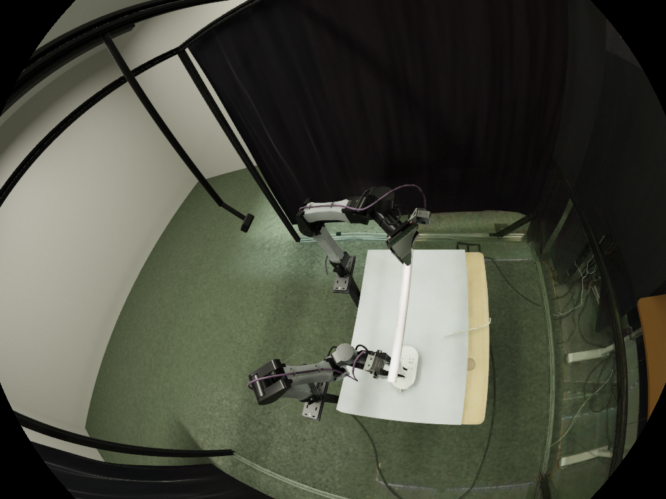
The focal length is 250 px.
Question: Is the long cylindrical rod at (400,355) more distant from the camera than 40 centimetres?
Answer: yes

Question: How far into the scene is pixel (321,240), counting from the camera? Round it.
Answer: 99 centimetres

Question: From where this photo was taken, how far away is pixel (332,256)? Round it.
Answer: 107 centimetres

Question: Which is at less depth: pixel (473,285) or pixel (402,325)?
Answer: pixel (402,325)

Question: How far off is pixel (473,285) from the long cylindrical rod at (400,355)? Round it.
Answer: 64 centimetres

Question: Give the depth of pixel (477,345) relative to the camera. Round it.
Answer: 84 centimetres

